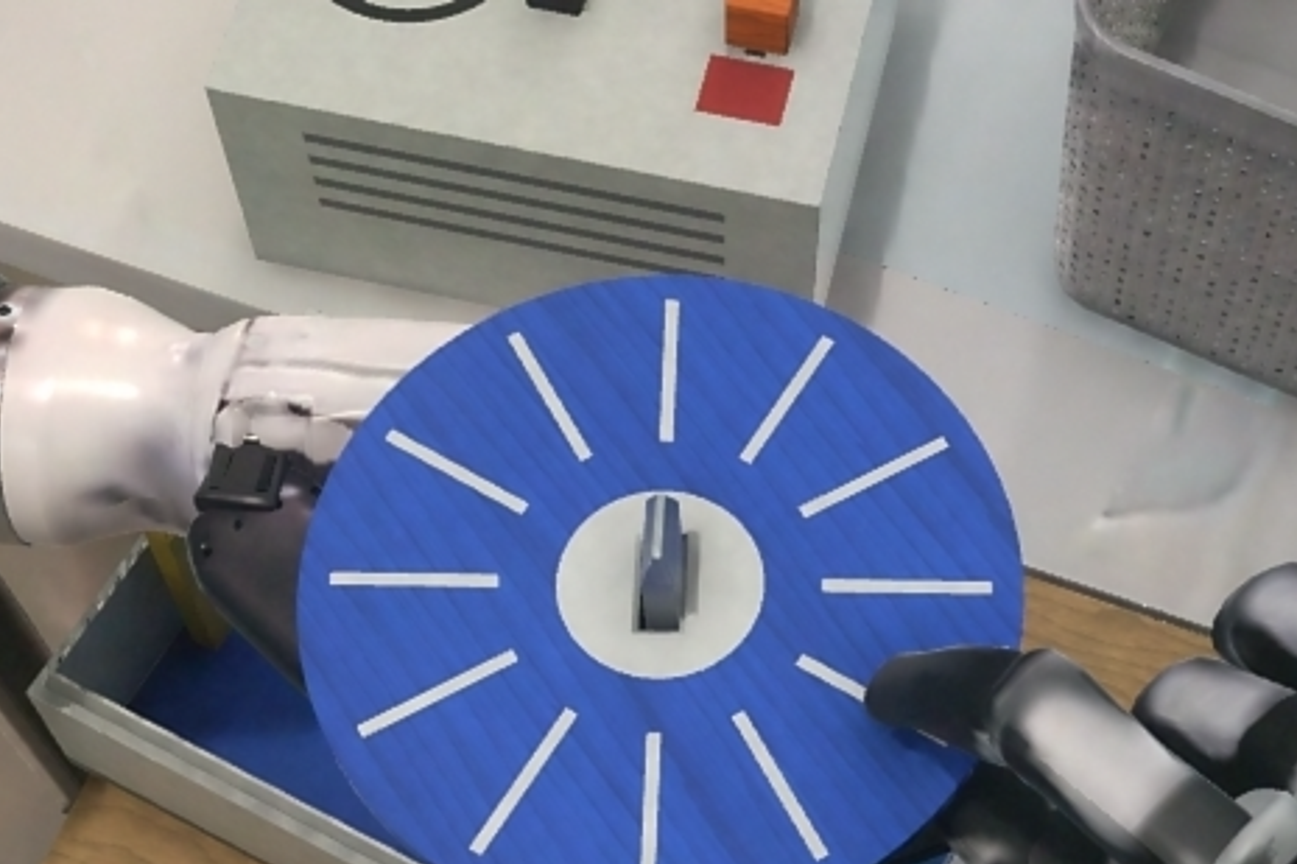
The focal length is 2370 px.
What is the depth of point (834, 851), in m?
0.347
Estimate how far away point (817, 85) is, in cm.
65.1
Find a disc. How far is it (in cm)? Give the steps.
Position in the image: (845, 468)
Edges: (296, 606), (1023, 606)
Span in pixels = 1023 - 296 = 727 px
Real span ~ 11.1 cm
Depth = focal length * real span / span in pixels = 2370 * 11.1 / 727 = 36.2 cm
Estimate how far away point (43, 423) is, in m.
0.474
